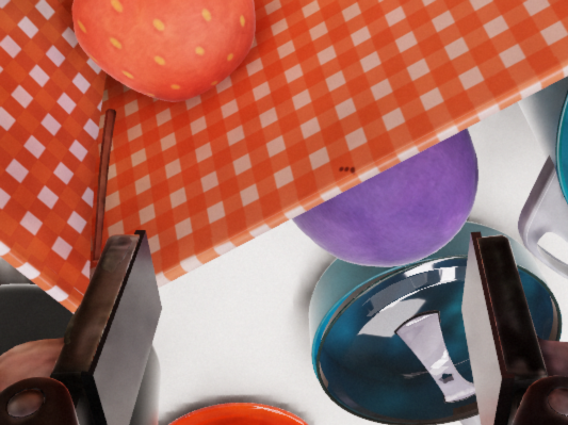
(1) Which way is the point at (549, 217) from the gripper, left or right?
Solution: Right
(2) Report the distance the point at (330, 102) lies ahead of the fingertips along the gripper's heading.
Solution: 53 millimeters
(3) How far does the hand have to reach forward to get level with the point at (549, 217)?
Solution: 58 millimeters
